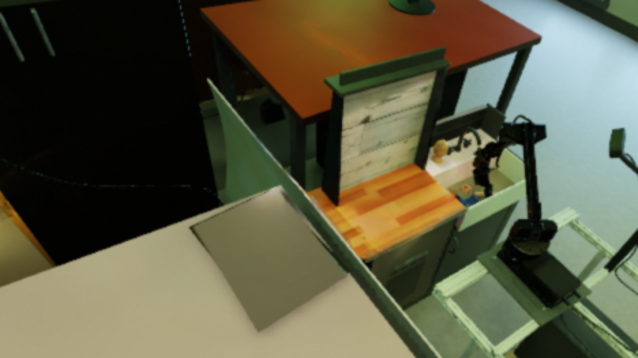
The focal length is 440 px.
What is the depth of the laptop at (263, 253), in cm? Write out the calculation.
Physical size ≈ 20.9 cm
Edges: (226, 278), (307, 226)
Size in pixels = √((307 − 226)² + (278 − 226)²) = 96 px
Distance from the camera = focal length × physical size / size in pixels = 440 × 20.9 / 96 = 95.8 cm
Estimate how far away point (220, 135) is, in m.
2.253
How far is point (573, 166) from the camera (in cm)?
243.4
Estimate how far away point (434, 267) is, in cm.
156.1
